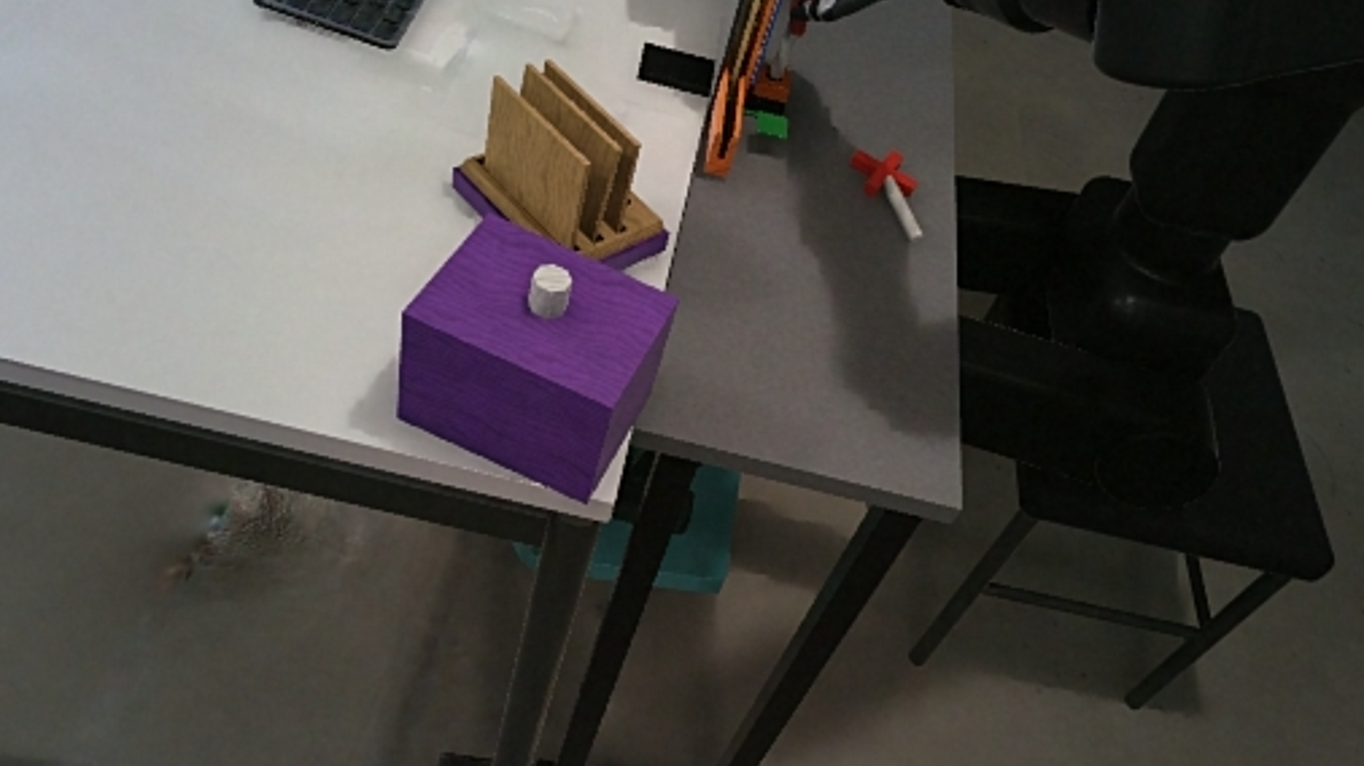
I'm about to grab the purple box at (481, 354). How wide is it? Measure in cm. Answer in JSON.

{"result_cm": 17.0}

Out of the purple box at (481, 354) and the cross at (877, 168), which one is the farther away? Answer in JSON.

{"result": "cross"}

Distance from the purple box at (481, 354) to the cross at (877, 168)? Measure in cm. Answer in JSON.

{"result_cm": 50.0}

